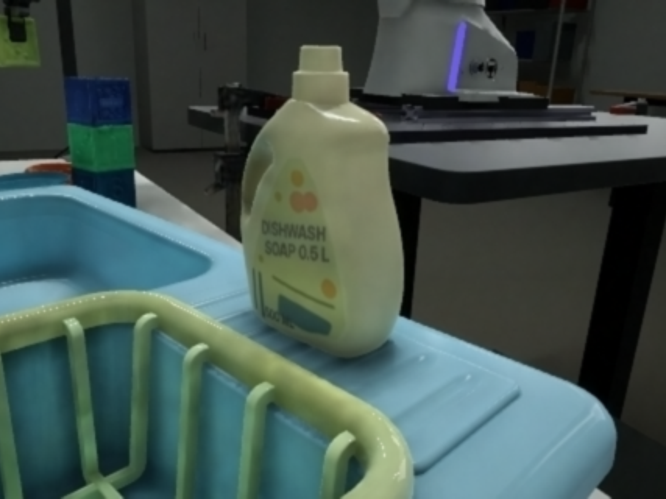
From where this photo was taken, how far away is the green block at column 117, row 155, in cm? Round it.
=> I'd estimate 72 cm.
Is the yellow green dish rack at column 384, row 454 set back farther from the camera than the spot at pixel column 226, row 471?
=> no
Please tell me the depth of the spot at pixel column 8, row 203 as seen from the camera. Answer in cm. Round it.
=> Maybe 38 cm.
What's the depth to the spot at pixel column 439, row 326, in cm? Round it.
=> 201 cm, roughly.
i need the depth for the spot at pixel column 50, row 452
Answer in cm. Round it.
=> Roughly 21 cm from the viewpoint.
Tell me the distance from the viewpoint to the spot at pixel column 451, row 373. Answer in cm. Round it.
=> 18 cm.
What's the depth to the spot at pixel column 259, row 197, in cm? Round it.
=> Depth: 19 cm.
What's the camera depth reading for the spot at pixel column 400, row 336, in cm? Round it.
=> It's 20 cm away.
